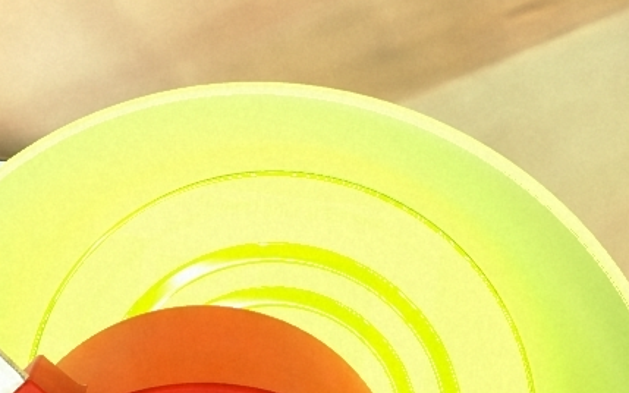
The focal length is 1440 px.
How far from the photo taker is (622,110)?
248 mm

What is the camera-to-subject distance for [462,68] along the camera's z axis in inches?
9.77

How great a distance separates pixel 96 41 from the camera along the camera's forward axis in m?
0.25

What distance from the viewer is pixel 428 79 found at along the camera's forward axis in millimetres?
248

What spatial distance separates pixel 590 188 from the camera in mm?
250

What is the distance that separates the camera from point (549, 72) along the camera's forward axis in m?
0.25

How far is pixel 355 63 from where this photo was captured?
248mm

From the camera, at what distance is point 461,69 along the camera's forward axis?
0.814 feet

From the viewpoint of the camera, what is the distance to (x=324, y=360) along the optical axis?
168 millimetres
